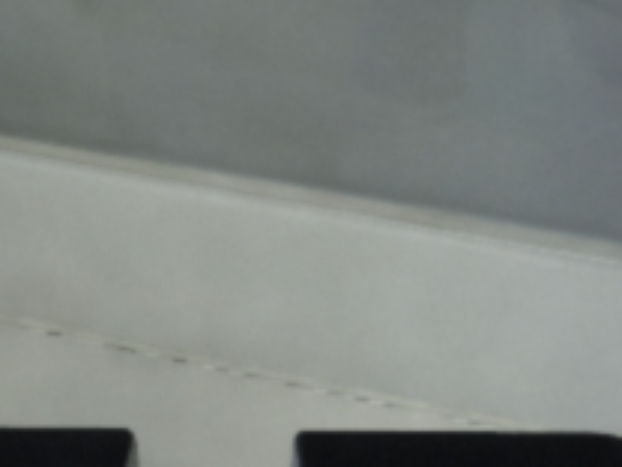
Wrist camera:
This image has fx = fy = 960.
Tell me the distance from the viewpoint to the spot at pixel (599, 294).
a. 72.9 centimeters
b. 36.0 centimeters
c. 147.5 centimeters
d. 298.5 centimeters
b.
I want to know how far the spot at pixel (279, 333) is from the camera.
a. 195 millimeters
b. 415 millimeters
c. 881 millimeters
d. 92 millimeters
b.
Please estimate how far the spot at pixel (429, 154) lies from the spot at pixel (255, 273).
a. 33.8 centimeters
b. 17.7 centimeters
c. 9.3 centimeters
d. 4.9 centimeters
c.
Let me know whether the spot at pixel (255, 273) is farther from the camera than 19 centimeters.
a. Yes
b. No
a.
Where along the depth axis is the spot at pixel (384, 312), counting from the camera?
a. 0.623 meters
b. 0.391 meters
b.
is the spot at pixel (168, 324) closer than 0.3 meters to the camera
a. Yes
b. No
b.
